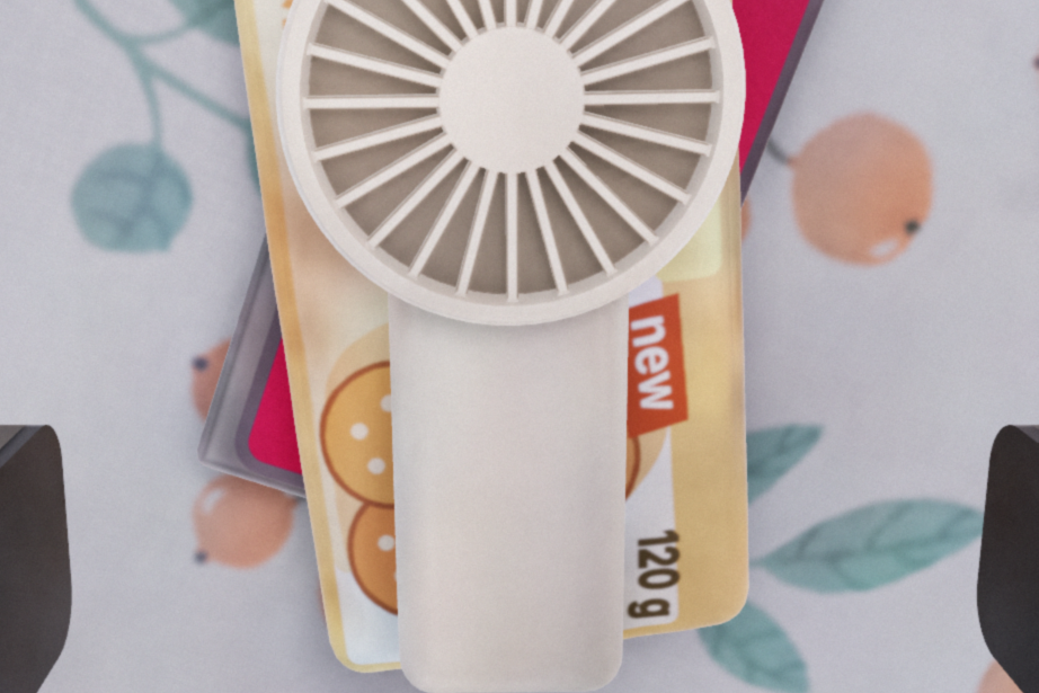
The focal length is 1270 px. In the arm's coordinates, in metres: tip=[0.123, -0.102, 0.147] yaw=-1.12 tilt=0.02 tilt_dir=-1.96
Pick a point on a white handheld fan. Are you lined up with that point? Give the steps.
White handheld fan: at (573, 154)
Where the gripper would land: (496, 334)
Offset right in the image: about 0.010 m
Offset up in the image: about 0.027 m
Image right, in the arm's axes = (cos(yaw), sin(yaw)) = (cos(-1.12), sin(-1.12)) = (0.436, -0.900)
Image up, in the arm's axes = (-sin(yaw), cos(yaw)) = (0.900, 0.436)
Move = offset right * image right + offset up * image up = 0.010 * (0.436, -0.900) + 0.027 * (0.900, 0.436) = (0.029, 0.003) m
Target = tip + move = (0.123, -0.102) + (0.029, 0.003) = (0.152, -0.099) m
Length of the move = sqrt(0.029^2 + 0.003^2) = 0.029 m
Lined up (within 0.02 m)? 0.029 >= 0.02, so no
